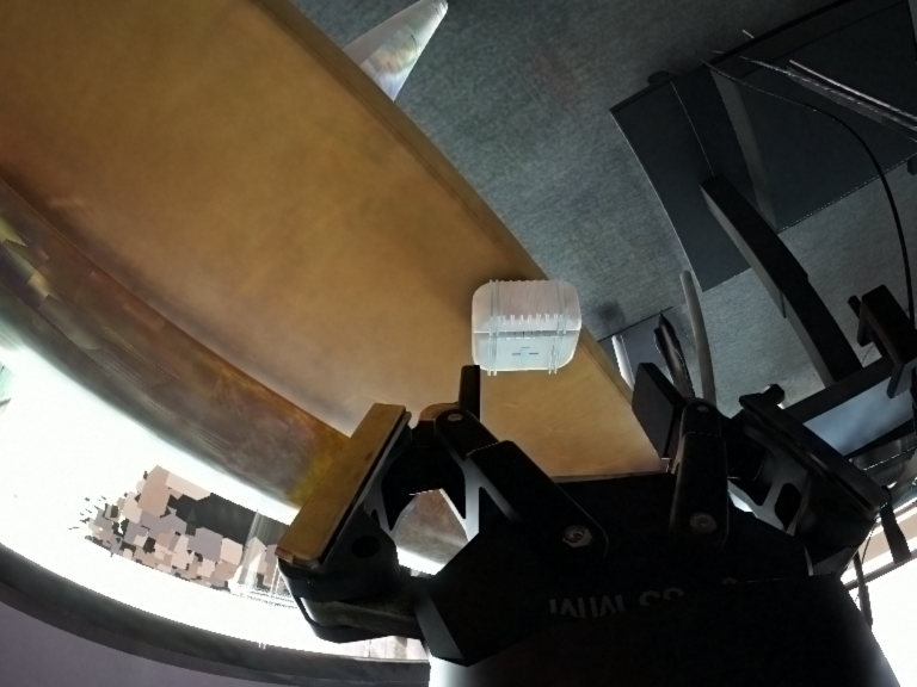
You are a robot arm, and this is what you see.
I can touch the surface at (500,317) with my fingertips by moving 2.3 cm left, 2.0 cm up and 1.6 cm forward.
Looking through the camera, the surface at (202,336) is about 22.2 cm away.
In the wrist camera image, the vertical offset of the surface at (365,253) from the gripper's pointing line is 4.6 cm up.
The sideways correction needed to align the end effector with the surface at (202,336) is 19.5 cm left.
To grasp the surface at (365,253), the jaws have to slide left.
